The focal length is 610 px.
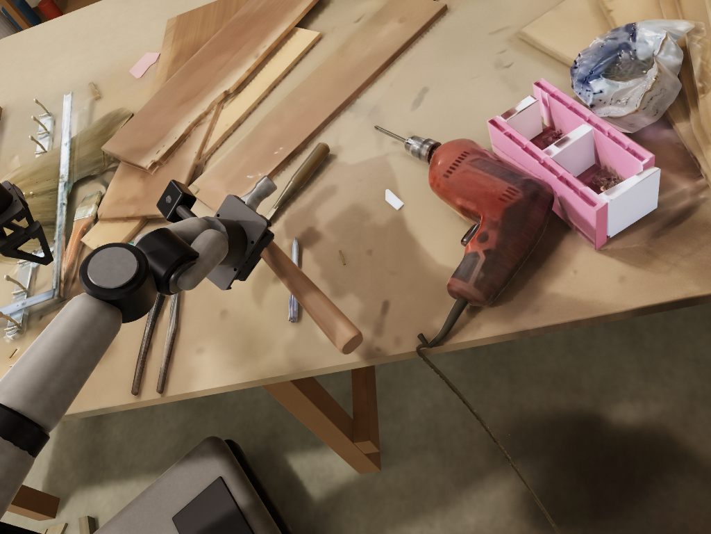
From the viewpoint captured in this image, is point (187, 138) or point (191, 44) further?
point (191, 44)

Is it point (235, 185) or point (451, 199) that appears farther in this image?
point (235, 185)

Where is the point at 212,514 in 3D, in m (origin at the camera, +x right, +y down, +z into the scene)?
(-0.336, 0.579, 1.436)

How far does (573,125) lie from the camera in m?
0.809

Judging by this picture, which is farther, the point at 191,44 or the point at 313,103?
the point at 191,44

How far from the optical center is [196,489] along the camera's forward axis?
1.493m

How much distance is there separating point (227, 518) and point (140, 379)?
69.3cm

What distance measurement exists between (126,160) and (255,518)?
33.18 inches

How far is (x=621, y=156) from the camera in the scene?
2.428 feet

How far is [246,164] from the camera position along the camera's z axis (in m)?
1.044

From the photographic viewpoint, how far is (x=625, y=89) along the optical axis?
0.779 m

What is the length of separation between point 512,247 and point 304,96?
535 mm

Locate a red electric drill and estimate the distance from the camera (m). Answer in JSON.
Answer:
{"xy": [509, 204], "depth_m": 0.749}

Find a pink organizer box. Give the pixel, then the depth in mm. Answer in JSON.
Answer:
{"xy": [605, 211], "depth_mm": 703}

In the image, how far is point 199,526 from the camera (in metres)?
1.429

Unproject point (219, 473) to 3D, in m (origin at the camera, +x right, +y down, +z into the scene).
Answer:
(-0.334, 0.503, 1.498)

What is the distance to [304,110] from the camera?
1075 mm

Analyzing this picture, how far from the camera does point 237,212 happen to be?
0.737 metres

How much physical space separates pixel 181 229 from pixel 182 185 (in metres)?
0.111

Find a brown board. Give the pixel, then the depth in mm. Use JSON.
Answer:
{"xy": [139, 188], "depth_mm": 1099}
